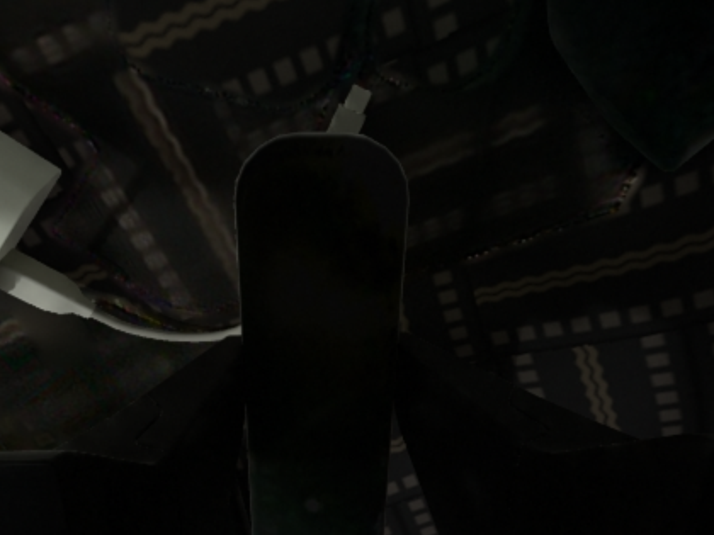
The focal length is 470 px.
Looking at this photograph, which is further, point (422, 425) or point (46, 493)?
point (422, 425)

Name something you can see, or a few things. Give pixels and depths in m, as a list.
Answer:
- white cable (41,282): 0.130 m
- dark keypad phone (313,503): 0.108 m

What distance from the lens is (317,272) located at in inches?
3.54

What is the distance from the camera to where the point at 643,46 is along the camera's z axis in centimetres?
11.9

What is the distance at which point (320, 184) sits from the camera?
0.084m

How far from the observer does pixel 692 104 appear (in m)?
0.122

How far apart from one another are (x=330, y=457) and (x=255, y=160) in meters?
0.067

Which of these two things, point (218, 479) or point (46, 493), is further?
point (218, 479)

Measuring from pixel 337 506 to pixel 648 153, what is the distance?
11.9 centimetres

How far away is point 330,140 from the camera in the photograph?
83mm

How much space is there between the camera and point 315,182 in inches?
3.31

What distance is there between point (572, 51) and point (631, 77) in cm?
1.5

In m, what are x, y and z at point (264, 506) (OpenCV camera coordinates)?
(-0.023, 0.057, 0.108)

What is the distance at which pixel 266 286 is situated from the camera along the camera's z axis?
0.090 meters

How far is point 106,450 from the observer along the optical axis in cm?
5.2

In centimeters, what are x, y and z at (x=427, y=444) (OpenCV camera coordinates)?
(1.2, 3.2, 8.6)

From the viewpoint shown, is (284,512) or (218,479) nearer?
(218,479)

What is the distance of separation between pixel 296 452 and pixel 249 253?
0.156ft
